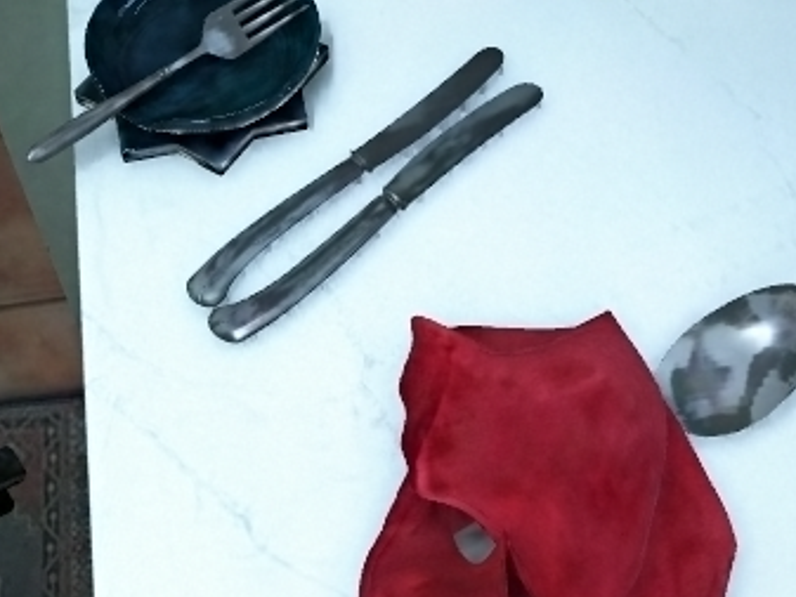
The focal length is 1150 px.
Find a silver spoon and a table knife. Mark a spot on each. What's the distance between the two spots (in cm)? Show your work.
Silver spoon: at (752, 343), depth ≈ 53.7 cm
Table knife: at (270, 307), depth ≈ 56.5 cm
Gap in the image plane ≈ 22.6 cm
Depth gap = 56.5 - 53.7 = 2.8 cm
Distance = √(gap in the image plane² + depth gap²) = √(22.6² + 2.8²) = 22.8 cm
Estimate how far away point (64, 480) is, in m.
1.544
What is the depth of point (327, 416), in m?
0.541
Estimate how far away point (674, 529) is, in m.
0.495
